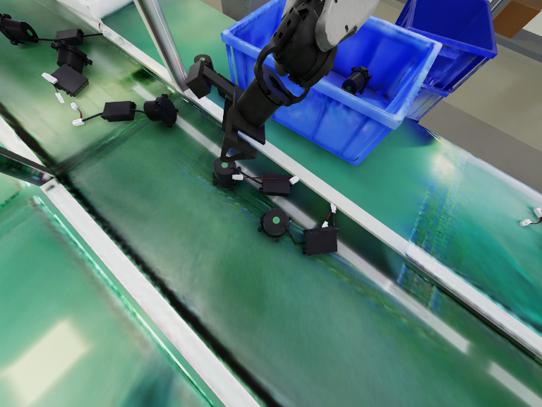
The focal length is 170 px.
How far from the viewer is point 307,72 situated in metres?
0.216

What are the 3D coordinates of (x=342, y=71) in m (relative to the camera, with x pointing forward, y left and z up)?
(0.613, -0.266, 0.491)

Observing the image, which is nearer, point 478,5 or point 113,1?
point 113,1

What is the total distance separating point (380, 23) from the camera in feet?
1.559

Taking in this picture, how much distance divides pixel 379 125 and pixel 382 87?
34.9 cm

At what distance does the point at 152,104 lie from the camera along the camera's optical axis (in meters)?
0.468

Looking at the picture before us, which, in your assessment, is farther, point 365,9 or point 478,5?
point 478,5

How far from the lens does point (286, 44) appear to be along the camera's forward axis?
19.7cm

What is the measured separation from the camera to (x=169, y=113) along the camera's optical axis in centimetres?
48.8

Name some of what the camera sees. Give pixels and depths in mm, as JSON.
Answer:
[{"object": "black cylindrical component", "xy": [20, 32], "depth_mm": 573}]

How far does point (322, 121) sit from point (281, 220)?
297 mm

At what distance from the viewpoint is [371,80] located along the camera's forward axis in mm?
585

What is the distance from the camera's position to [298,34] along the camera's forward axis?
18.3 cm

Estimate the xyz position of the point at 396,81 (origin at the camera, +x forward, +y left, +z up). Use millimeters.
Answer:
(550, -417, 405)

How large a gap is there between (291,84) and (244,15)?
0.628m

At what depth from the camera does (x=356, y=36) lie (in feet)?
1.717

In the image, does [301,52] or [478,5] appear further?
[478,5]

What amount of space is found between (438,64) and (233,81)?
904mm
